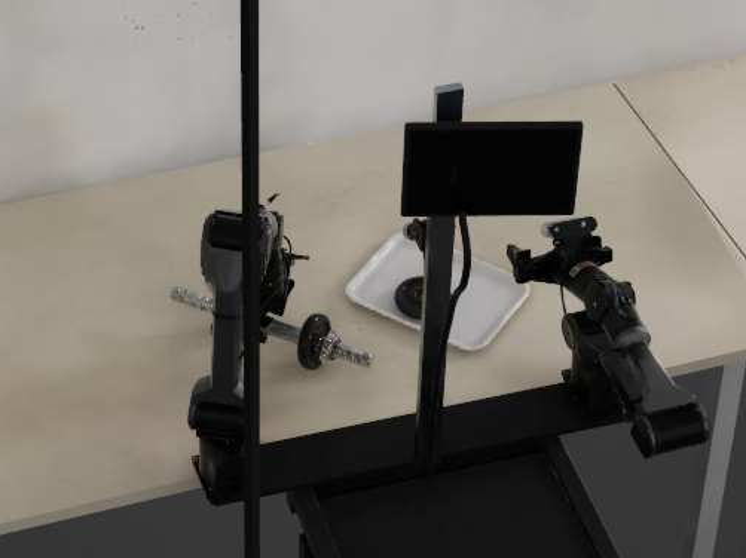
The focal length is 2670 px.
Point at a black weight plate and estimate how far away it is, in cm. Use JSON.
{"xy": [308, 345], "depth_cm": 421.2}
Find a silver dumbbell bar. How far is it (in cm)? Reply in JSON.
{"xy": [204, 304], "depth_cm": 429.7}
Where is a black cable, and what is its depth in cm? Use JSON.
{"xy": [442, 355], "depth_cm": 388.7}
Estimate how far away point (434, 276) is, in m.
3.82
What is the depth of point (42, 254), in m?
4.46
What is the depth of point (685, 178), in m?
4.63
